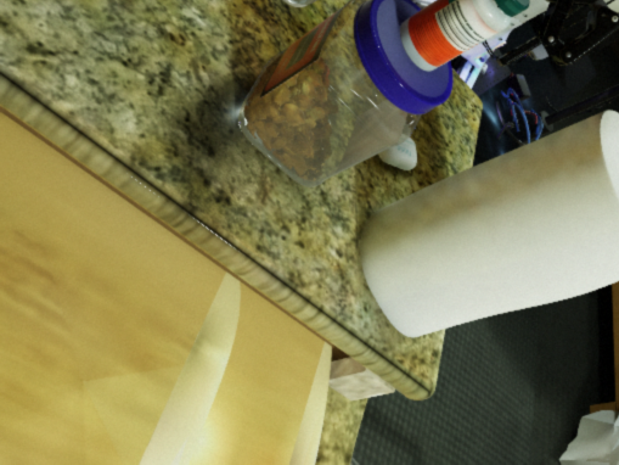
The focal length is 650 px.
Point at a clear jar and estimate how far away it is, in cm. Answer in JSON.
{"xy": [310, 136], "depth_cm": 60.0}
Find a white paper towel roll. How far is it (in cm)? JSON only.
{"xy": [552, 231], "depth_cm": 55.6}
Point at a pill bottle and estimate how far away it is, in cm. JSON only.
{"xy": [470, 1], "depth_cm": 52.2}
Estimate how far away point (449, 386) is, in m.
2.254
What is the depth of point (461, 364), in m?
2.347
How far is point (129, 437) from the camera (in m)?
0.539
